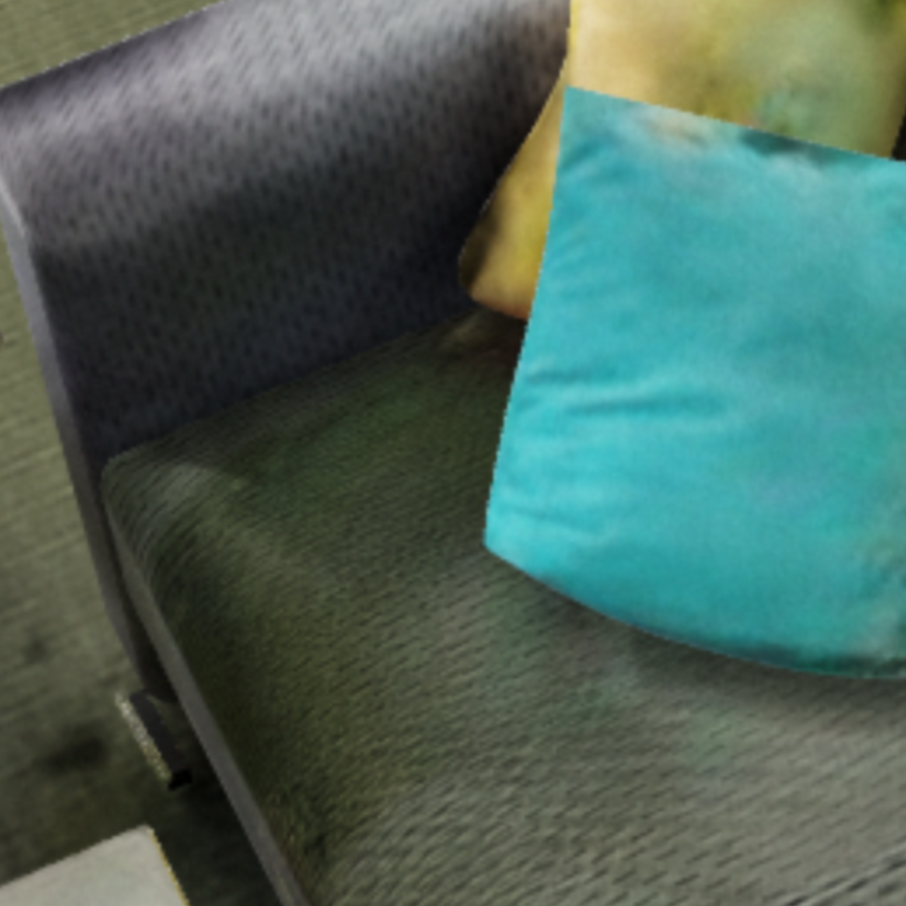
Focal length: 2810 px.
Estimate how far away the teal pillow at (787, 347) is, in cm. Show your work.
Actual size: about 30.1 cm
Endpoints: (722, 654), (831, 147)
Apparent size = sqrt((831 - 722)^2 + (654 - 147)^2) = 519 px
Depth = focal length * actual size / apparent size = 2810 * 30.1 / 519 = 163.0 cm
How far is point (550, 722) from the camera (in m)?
1.654
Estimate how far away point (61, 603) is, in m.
2.286
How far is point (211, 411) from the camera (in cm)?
190.4
